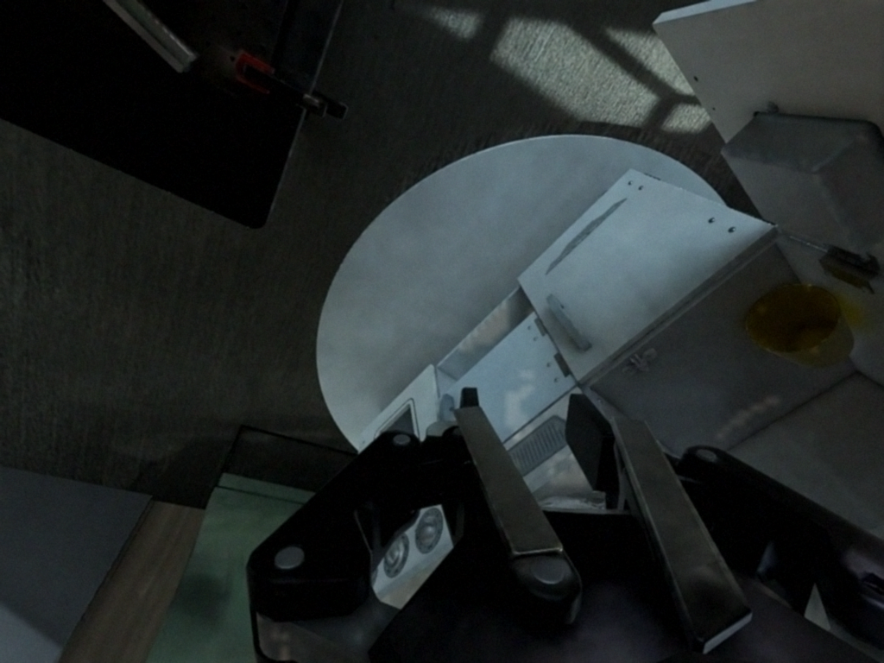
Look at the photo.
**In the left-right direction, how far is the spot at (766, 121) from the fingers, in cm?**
Estimate: 18.3 cm right.

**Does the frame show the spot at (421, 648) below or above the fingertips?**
In the frame, the spot at (421, 648) is below the fingertips.

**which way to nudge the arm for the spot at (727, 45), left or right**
I'm going with right.

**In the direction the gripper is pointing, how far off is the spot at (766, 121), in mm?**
147 mm ahead.

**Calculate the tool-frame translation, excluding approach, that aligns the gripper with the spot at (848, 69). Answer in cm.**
It's 16.8 cm right and 15.3 cm up.

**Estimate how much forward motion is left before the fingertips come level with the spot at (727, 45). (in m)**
That'd be 0.135 m.

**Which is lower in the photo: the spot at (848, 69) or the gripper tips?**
In the photo, the gripper tips appear lower than the spot at (848, 69).

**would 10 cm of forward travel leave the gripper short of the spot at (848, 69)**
no

